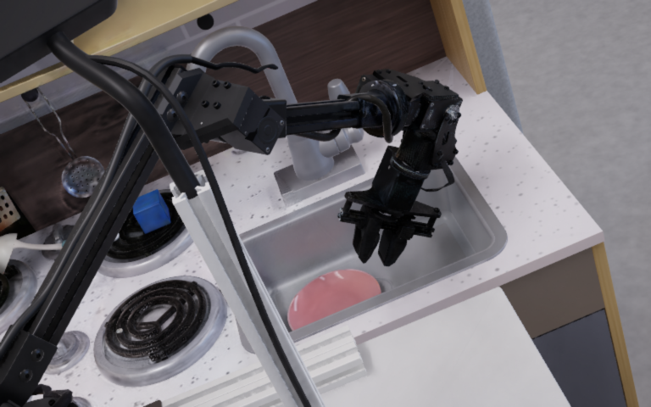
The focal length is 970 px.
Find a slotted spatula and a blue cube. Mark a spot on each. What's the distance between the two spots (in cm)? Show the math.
Slotted spatula: pixel (12, 219), depth ~ 106.9 cm
Blue cube: pixel (153, 219), depth ~ 103.2 cm
Difference in the image plane ~ 16.2 cm
Depth difference = 106.9 - 103.2 = 3.7 cm
Straight-line distance = sqrt(difference in the image plane**2 + depth difference**2) = sqrt(16.2**2 + 3.7**2) = 16.6 cm
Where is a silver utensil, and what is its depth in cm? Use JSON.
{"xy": [83, 189], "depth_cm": 107.2}
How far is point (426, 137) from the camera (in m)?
0.877
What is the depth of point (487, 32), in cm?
125.0
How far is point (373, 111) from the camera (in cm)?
79.7
